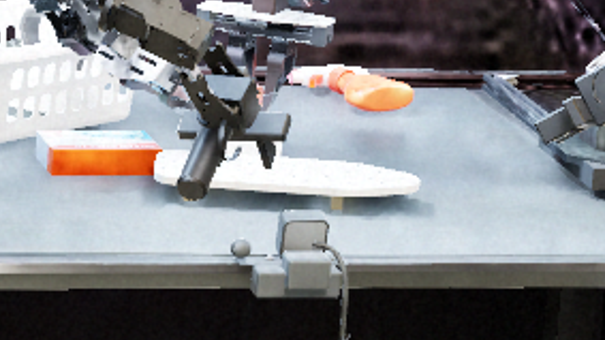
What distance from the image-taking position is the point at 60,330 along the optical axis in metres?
4.079

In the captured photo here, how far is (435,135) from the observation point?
383.1cm

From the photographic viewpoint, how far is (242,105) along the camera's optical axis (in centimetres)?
284.0

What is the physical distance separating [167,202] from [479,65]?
2.490 feet

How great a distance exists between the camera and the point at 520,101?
3.950m

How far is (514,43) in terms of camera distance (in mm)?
4109

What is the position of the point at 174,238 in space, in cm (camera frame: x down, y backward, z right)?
(6.8, -333.0, -12.8)

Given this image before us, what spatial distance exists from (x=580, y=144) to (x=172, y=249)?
591 mm

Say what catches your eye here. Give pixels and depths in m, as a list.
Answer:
- white ironing board (351, 180): 3.488 m

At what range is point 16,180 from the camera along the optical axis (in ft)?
11.483

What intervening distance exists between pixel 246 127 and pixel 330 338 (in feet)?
4.394

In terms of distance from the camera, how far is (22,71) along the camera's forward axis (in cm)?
374.0

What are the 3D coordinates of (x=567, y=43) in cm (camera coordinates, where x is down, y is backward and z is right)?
(-15.7, -412.7, 33.1)

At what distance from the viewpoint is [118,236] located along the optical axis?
10.901 ft
